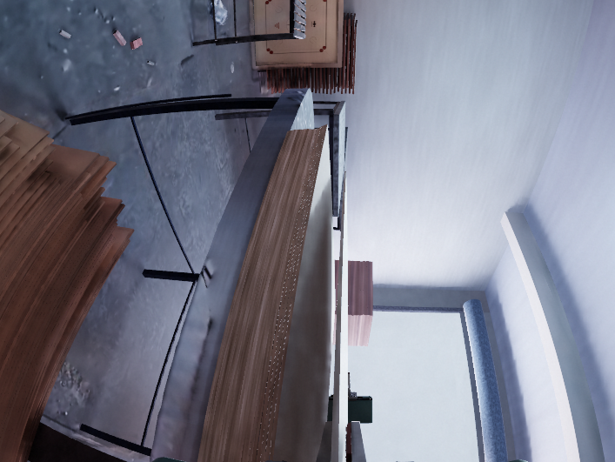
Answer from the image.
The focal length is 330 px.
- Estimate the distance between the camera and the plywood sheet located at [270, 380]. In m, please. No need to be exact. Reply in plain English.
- Roughly 0.26 meters from the viewpoint.
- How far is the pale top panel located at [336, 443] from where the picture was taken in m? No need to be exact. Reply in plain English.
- Approximately 0.13 meters.
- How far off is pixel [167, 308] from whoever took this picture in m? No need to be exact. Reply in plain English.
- Pixel [167, 308] sits about 1.67 meters away.
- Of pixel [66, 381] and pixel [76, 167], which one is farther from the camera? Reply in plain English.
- Pixel [66, 381].
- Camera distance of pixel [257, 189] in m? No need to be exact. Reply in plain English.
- The depth is 0.48 meters.
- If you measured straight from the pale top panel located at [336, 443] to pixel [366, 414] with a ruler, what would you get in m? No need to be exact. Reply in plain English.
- I get 0.84 meters.
